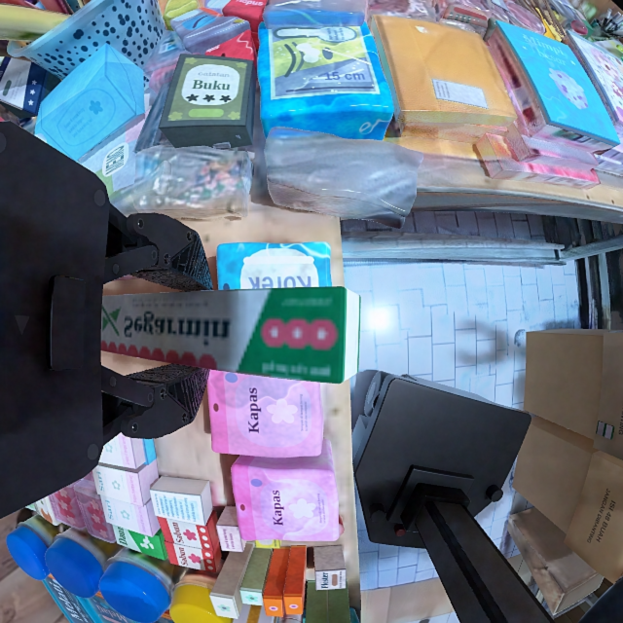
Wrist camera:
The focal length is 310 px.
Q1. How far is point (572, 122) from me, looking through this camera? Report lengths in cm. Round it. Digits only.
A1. 23

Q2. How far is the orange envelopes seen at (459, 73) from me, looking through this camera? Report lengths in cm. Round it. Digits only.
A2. 28

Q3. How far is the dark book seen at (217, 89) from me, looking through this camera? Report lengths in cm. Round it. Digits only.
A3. 28

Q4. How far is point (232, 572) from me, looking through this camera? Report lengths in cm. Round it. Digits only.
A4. 28

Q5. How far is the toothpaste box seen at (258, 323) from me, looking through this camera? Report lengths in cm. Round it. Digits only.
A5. 15

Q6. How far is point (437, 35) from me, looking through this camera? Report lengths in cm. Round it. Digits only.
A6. 29

